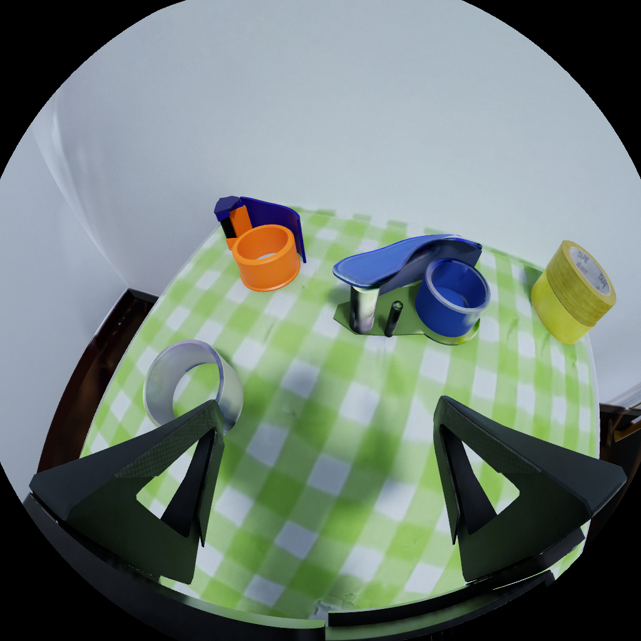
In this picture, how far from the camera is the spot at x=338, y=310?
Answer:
around 24.7 cm
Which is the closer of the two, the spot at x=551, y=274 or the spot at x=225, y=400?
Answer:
the spot at x=225, y=400
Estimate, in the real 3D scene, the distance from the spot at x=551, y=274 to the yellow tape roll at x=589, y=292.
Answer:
around 6.0 cm
